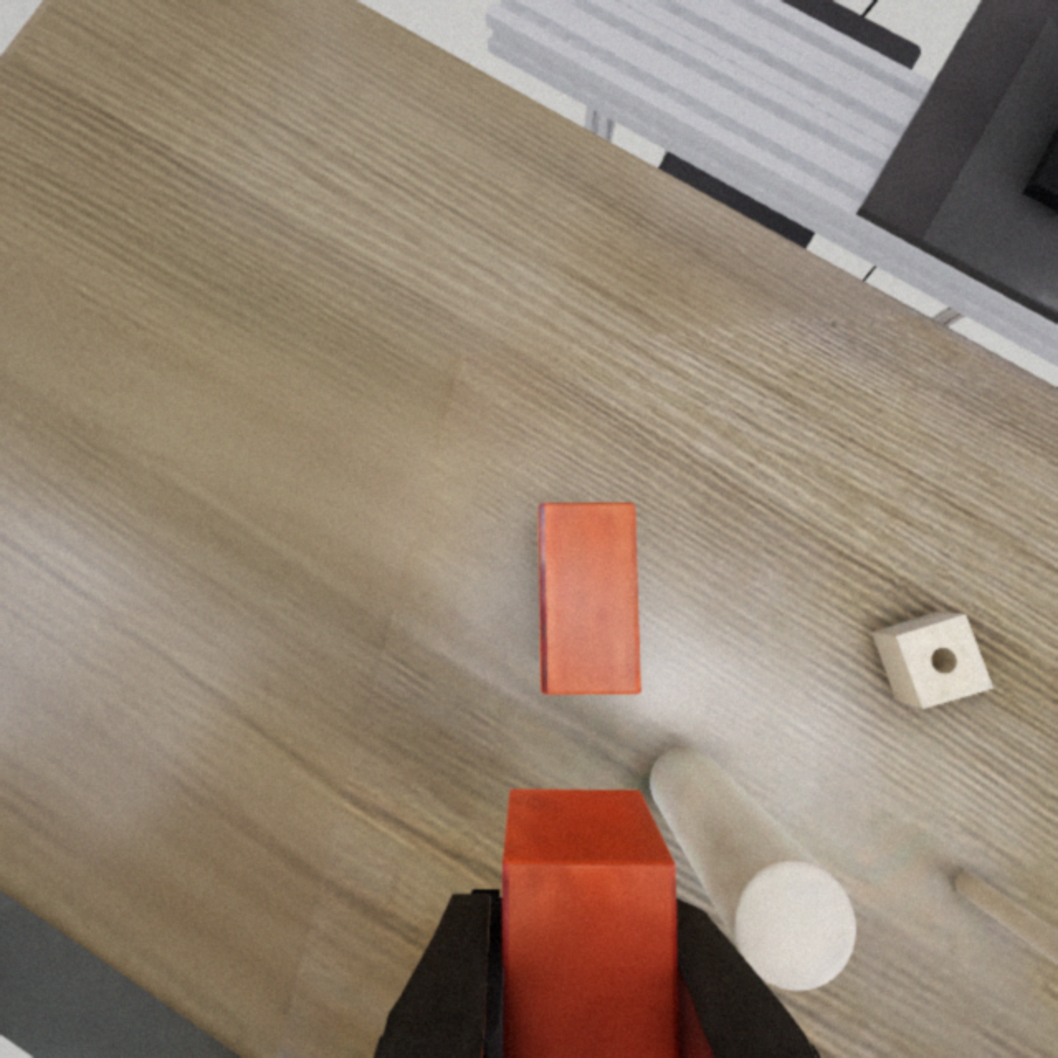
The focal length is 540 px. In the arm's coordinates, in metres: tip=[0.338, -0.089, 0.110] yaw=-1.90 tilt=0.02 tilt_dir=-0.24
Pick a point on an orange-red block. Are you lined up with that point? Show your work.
Orange-red block: at (607, 590)
Where the gripper would land: (554, 769)
Error right in the image ≈ 0.014 m
Error up in the image ≈ 0.073 m
Image right, in the arm's axes = (cos(yaw), sin(yaw)) = (cos(-1.90), sin(-1.90)) = (-0.323, -0.946)
Image up, in the arm's axes = (-sin(yaw), cos(yaw)) = (0.946, -0.323)
Move = error right × image right + error up × image up = 0.014 × (-0.323, -0.946) + 0.073 × (0.946, -0.323) = (0.065, -0.037) m
New position = tip + move = (0.338, -0.089) + (0.065, -0.037) = (0.403, -0.126) m
Length of the move = √(0.065² + (-0.037)²) = 0.075 m
Lined up (within 0.02 m)? 0.075 ≥ 0.02, so no
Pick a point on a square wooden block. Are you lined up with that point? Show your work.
Square wooden block: at (924, 663)
Where the gripper would land: (554, 769)
Error right in the image ≈ 0.142 m
Error up in the image ≈ 0.043 m
Image right, in the arm's axes = (cos(yaw), sin(yaw)) = (cos(-1.90), sin(-1.90)) = (-0.323, -0.946)
Image up, in the arm's axes = (-sin(yaw), cos(yaw)) = (0.946, -0.323)
Move = error right × image right + error up × image up = 0.142 × (-0.323, -0.946) + 0.043 × (0.946, -0.323) = (-0.005, -0.148) m
New position = tip + move = (0.338, -0.089) + (-0.005, -0.148) = (0.333, -0.237) m
Length of the move = √((-0.005)² + (-0.148)²) = 0.148 m
Lined up (within 0.02 m)? 0.148 ≥ 0.02, so no
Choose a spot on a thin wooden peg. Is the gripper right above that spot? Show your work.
Thin wooden peg: at (1037, 928)
Where the gripper would land: (554, 769)
Error right in the image ≈ 0.160 m
Error up in the image ≈ -0.041 m
Image right, in the arm's axes = (cos(yaw), sin(yaw)) = (cos(-1.90), sin(-1.90)) = (-0.323, -0.946)
Image up, in the arm's axes = (-sin(yaw), cos(yaw)) = (0.946, -0.323)
Move = error right × image right + error up × image up = 0.160 × (-0.323, -0.946) + (-0.041) × (0.946, -0.323) = (-0.090, -0.138) m
New position = tip + move = (0.338, -0.089) + (-0.090, -0.138) = (0.248, -0.227) m
Length of the move = √((-0.090)² + (-0.138)²) = 0.165 m
Lined up (within 0.02 m)? 0.165 ≥ 0.02, so no
